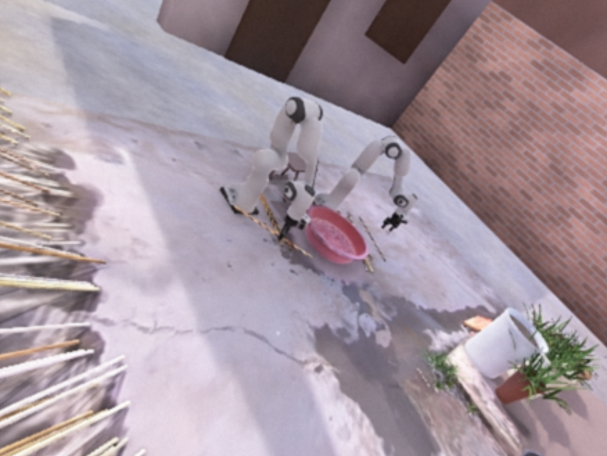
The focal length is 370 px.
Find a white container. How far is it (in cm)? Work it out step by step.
Pixel: (485, 344)
Edges: (478, 369), (533, 325)
Apparent size = √((533 - 478)² + (369 - 325)²) = 70 px
Actual size ≈ 47.8 cm
Depth = focal length × actual size / apparent size = 370 × 47.8 / 70 = 252.7 cm
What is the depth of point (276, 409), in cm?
139.9
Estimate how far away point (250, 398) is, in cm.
136.6
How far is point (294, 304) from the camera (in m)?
1.874
